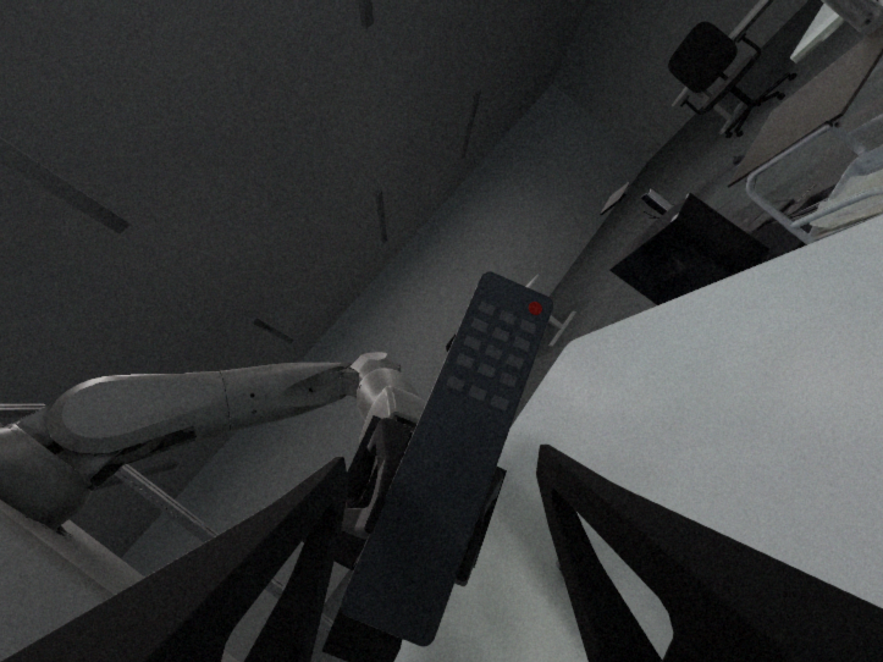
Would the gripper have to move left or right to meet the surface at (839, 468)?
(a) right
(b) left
(a) right
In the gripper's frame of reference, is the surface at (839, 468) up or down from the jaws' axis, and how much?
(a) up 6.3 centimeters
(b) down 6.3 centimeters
(b) down 6.3 centimeters
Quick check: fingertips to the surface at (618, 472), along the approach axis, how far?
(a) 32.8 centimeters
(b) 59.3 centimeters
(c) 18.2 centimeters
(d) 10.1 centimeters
(c) 18.2 centimeters
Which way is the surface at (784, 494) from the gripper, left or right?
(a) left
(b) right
(b) right
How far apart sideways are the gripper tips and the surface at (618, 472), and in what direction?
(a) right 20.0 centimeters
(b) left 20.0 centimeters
(a) right 20.0 centimeters
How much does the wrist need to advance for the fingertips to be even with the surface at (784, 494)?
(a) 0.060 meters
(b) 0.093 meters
(a) 0.060 meters
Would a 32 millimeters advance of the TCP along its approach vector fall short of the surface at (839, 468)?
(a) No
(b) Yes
(b) Yes
